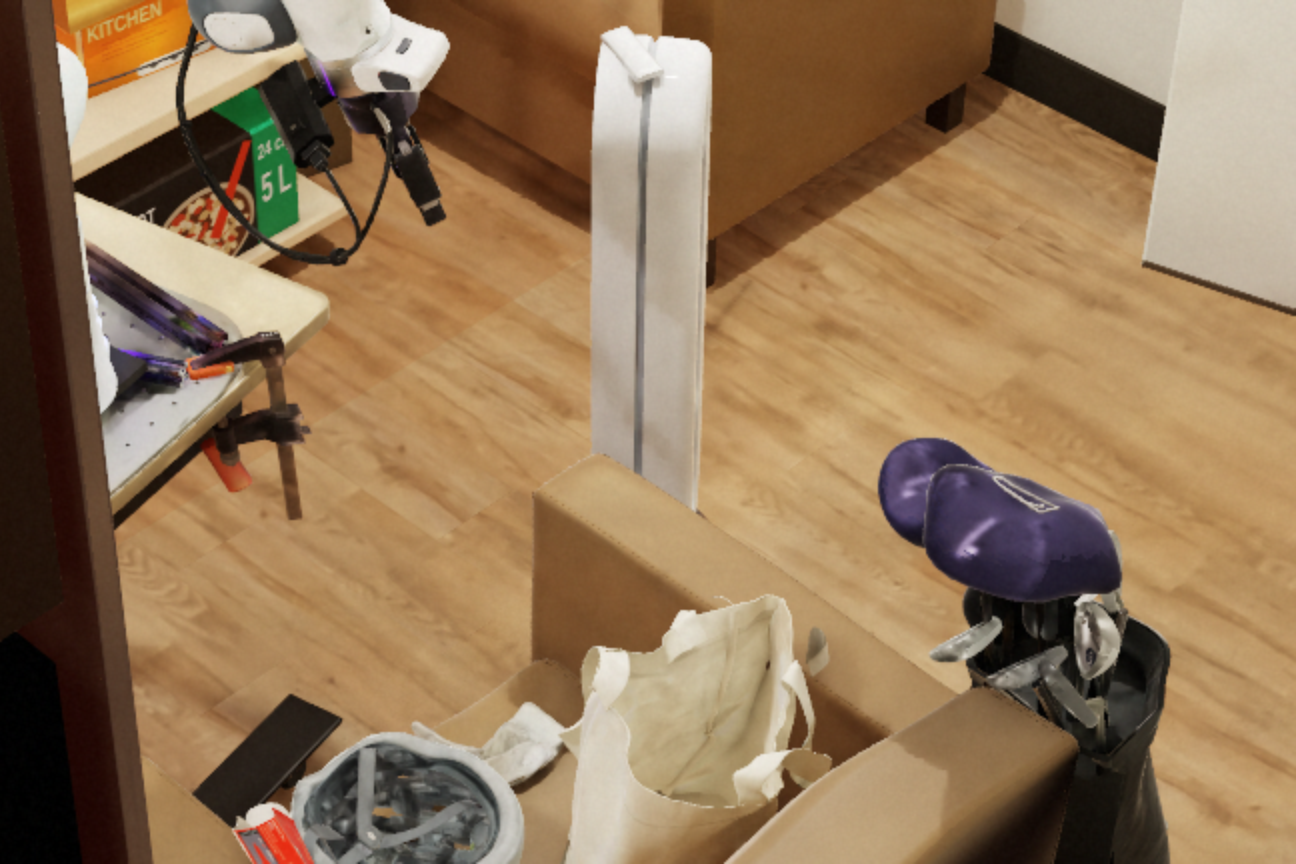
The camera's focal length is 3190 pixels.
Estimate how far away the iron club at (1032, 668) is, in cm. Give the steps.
Actual size ≈ 8.2 cm
Edge pixels: (992, 686), (1067, 653)
Size in pixels = √((1067 - 992)² + (686 - 653)²) = 82 px
Distance = focal length · actual size / size in pixels = 3190 · 8.2 / 82 = 319.0 cm
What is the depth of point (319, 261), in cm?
306.3
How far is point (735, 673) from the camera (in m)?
3.27
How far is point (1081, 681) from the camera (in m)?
3.18
